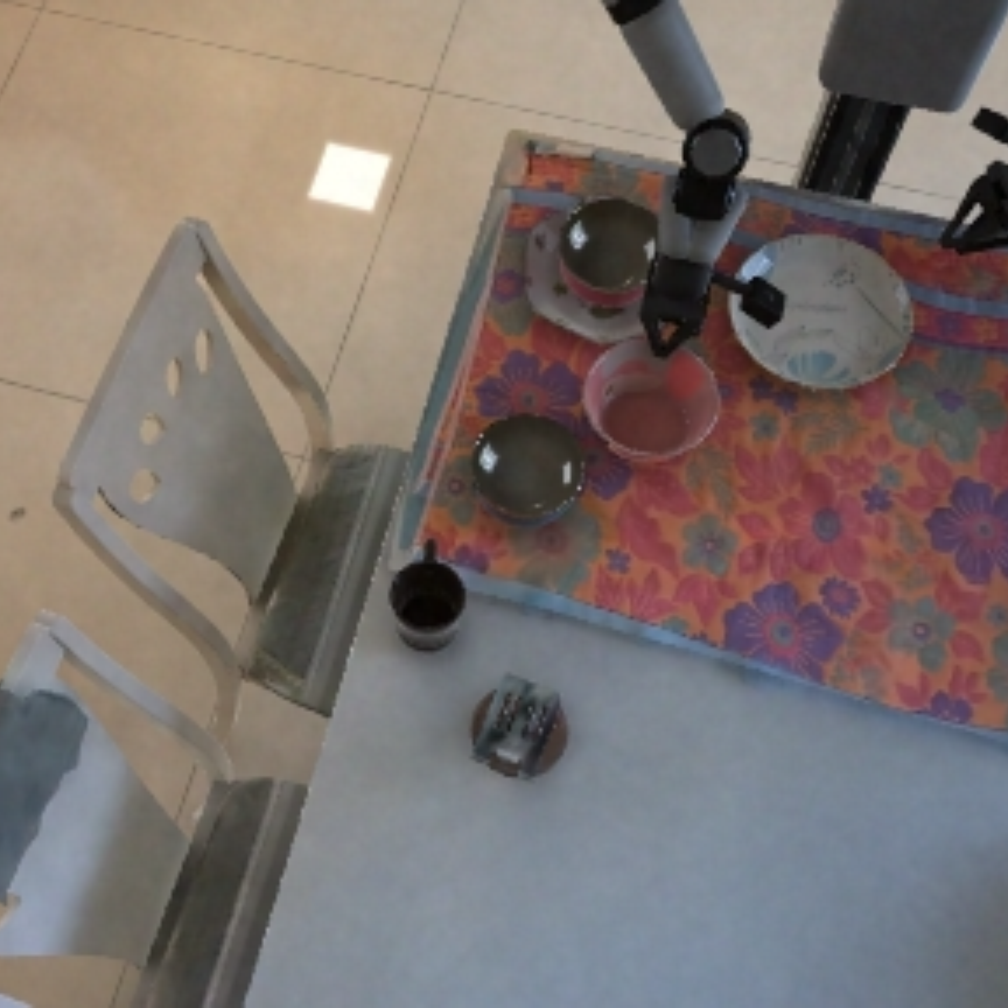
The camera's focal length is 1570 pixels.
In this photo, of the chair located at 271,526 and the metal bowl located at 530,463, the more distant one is the chair.
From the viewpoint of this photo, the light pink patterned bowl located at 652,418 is 5.7 ft away.
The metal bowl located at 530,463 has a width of 0.4 ft.
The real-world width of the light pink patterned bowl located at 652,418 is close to 0.5 ft.
